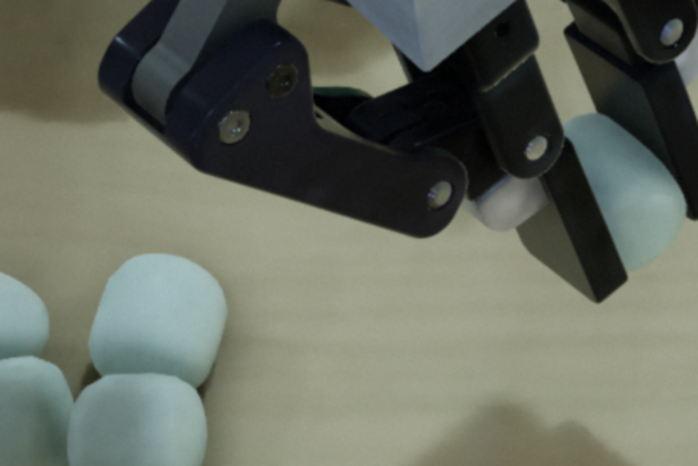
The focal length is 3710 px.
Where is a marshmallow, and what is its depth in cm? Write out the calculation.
Position in the image: (147, 433)
Endpoints: (67, 436), (207, 436)
Span in the image = 207 − 67 = 140 px
True span ≈ 2.6 cm
Depth = focal length × true span ÷ span in the image = 3710 × 2.6 ÷ 140 = 68.9 cm
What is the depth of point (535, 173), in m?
0.594
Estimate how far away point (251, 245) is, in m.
0.731
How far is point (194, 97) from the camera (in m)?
0.546
